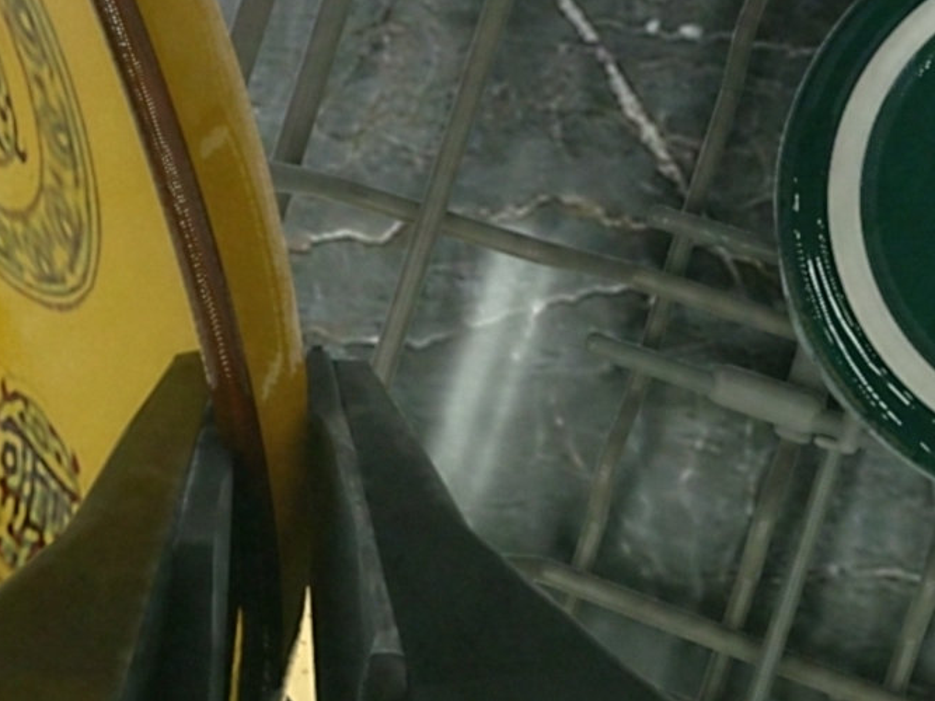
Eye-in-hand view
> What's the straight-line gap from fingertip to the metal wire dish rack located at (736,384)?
About 204 mm.
